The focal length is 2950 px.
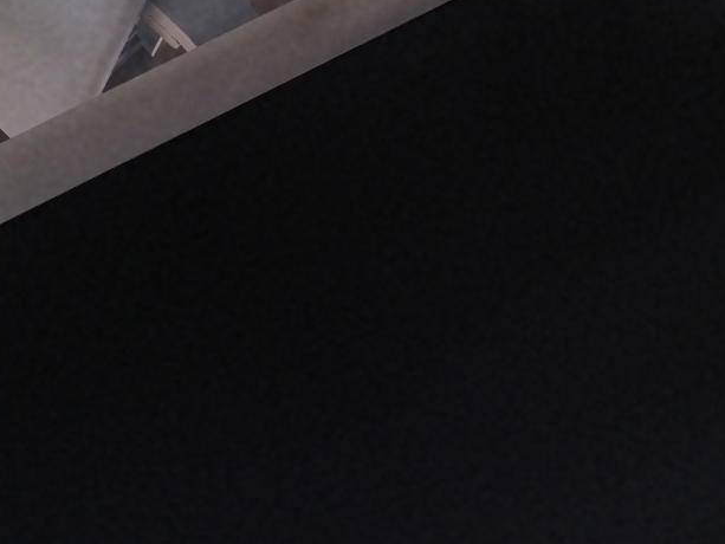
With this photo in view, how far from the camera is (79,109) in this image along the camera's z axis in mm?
638

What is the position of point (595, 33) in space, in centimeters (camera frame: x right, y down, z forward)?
(5.1, -5.2, 64.7)

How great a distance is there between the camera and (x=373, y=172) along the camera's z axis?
626 millimetres

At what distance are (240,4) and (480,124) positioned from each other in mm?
98

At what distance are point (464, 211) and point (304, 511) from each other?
8.0cm

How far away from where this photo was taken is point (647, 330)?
1.970ft

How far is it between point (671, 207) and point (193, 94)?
0.106 meters

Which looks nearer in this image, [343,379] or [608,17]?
[343,379]

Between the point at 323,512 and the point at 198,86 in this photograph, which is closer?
the point at 323,512

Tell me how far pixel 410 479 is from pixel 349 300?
1.77 inches

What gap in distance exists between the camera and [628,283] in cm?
60.8

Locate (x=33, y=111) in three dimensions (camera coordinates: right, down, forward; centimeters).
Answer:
(-8.9, -4.4, 80.1)

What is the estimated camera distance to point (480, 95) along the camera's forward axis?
0.638 metres

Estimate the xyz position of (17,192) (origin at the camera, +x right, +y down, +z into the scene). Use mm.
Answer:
(-73, -17, 625)

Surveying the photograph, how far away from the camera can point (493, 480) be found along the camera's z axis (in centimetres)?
58.1

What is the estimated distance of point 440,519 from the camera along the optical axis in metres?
0.576

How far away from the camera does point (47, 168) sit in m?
0.629

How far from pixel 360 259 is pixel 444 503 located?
61mm

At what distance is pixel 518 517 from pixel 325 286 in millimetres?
68

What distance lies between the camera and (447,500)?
22.78 inches

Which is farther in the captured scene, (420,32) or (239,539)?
(420,32)
